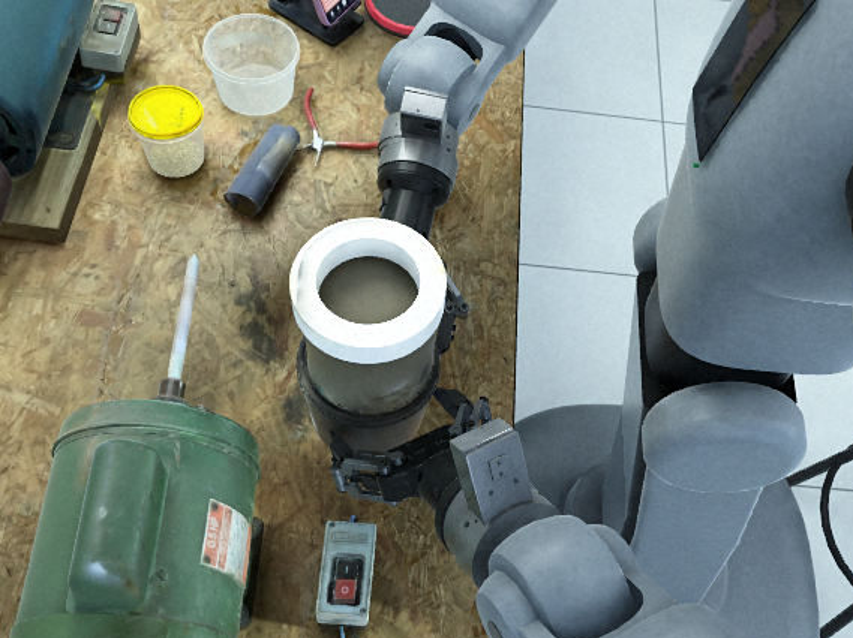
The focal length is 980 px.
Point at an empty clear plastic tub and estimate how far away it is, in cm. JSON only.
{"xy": [258, 56], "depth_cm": 119.0}
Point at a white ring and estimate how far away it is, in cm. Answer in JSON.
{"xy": [335, 246], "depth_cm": 73.4}
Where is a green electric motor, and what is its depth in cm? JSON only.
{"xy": [141, 496], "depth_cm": 69.9}
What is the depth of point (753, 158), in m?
0.62
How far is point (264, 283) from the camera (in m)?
1.05
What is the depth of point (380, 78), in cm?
95.0
